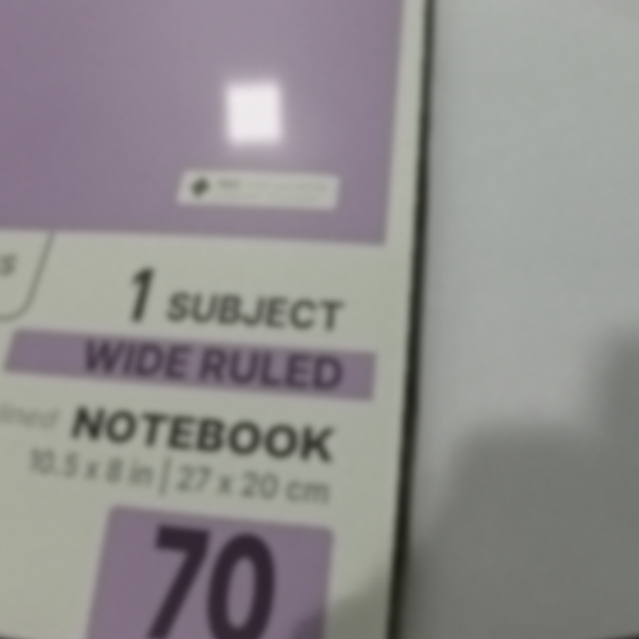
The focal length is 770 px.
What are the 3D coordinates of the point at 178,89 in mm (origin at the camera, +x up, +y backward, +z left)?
(62, -202, 39)

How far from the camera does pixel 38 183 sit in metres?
0.189

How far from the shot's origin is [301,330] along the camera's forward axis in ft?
0.531

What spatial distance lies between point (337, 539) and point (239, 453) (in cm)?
2.6

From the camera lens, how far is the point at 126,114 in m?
0.199

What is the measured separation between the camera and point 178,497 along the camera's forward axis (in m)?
0.145

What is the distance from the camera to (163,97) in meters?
0.201

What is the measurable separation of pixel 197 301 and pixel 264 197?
31 millimetres

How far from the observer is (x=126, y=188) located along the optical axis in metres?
0.185

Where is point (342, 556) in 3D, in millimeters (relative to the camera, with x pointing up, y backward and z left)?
(-43, -137, -4)

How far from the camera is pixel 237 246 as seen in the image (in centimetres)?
17.4

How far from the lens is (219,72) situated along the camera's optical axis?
205mm

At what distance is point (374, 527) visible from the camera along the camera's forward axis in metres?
0.140

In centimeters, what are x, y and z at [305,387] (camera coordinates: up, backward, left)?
(-1.4, -15.5, 0.3)
